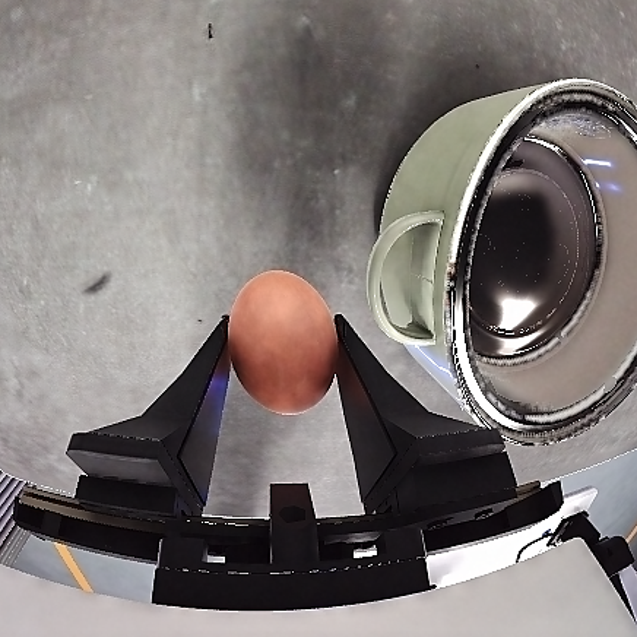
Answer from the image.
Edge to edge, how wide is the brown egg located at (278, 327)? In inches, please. ~1.6 in
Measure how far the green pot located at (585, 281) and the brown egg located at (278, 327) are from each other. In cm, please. ~31.0 cm
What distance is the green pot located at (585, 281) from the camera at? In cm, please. ~24.7 cm
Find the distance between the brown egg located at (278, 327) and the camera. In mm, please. ~120 mm
